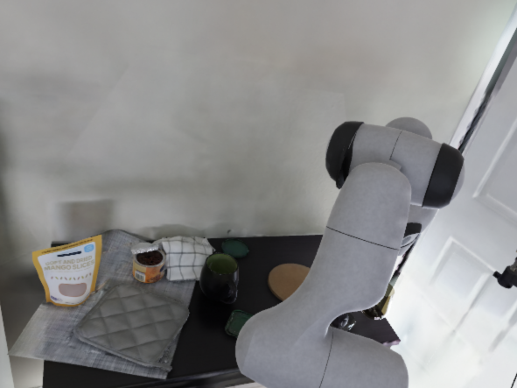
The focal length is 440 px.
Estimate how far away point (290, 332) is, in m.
0.60
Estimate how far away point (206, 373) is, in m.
1.03
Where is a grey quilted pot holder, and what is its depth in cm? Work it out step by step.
Pixel: (124, 312)
Edge pixels: (92, 308), (174, 338)
Apparent size = √((174 - 92)² + (338 - 308)²) = 87 px
Physical size ≈ 21.8 cm
Distance = focal length × physical size / apparent size = 440 × 21.8 / 87 = 110.3 cm
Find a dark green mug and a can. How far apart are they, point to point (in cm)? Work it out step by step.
Dark green mug: at (226, 281), depth ≈ 116.9 cm
Can: at (153, 275), depth ≈ 119.9 cm
Gap across the image ≈ 20.1 cm
Depth gap = 119.9 - 116.9 = 3.0 cm
Total distance = √(gap across the image² + depth gap²) = √(20.1² + 3.0²) = 20.3 cm
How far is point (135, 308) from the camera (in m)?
1.12
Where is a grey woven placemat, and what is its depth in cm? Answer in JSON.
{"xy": [55, 340], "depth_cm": 100.2}
